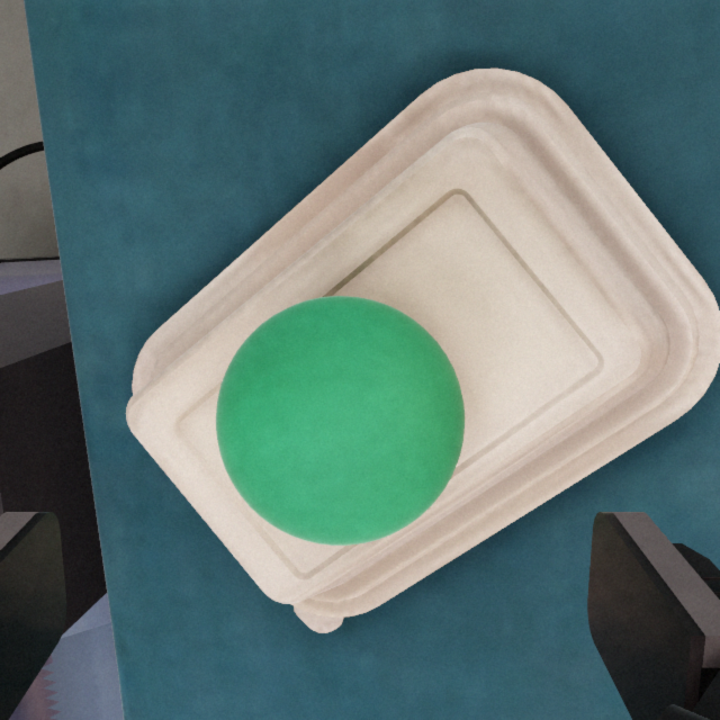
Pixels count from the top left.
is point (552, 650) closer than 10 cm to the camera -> no
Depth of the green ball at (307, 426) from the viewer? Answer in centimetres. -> 16.9 cm
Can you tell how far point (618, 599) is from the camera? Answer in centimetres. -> 11.4 cm
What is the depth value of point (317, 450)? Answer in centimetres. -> 16.9 cm
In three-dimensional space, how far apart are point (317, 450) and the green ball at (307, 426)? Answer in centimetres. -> 0.5 cm
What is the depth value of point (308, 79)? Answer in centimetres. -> 26.5 cm
